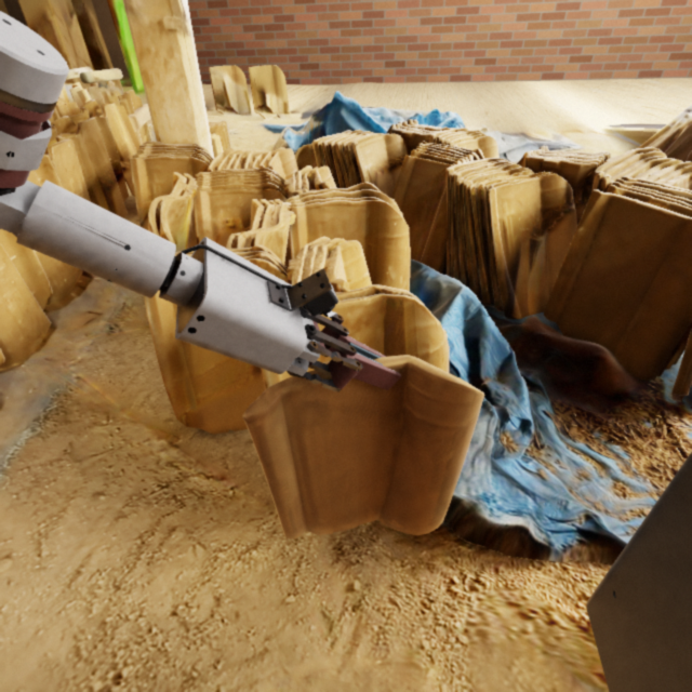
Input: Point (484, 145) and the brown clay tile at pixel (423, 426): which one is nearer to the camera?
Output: the brown clay tile at pixel (423, 426)
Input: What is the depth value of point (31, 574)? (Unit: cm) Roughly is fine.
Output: 60 cm
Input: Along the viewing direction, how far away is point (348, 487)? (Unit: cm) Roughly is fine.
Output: 53 cm
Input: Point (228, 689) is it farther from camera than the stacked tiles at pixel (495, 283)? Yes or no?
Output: no
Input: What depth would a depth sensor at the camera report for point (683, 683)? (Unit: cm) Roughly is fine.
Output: 23 cm
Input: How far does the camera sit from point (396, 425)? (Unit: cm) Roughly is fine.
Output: 47 cm
